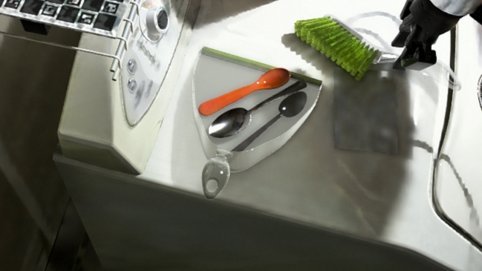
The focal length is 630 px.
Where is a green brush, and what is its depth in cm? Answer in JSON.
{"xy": [322, 34], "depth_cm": 105.5}
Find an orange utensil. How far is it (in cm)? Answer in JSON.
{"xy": [282, 74], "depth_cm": 104.1}
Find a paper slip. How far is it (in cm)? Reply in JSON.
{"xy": [362, 121], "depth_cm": 100.9}
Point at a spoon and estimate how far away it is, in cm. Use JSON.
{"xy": [241, 117], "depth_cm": 100.4}
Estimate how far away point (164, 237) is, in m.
1.196
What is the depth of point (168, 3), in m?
1.019
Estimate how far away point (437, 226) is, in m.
0.955
